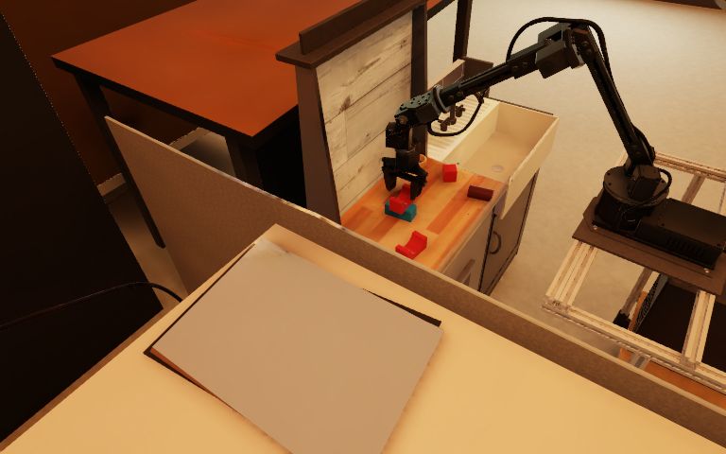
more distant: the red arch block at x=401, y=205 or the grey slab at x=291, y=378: red arch block
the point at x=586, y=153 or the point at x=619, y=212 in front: point at x=619, y=212
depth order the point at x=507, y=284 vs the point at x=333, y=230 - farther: point at x=507, y=284
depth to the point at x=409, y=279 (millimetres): 646
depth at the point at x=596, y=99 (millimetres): 2357
